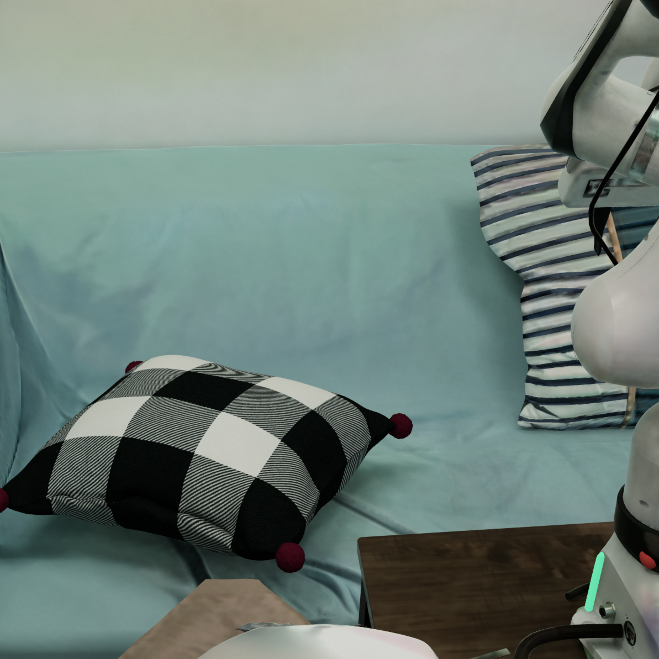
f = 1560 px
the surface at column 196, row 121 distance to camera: 2.47 m.
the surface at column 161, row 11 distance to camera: 2.38 m.
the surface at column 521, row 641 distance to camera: 1.51 m.
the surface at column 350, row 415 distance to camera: 1.93 m.
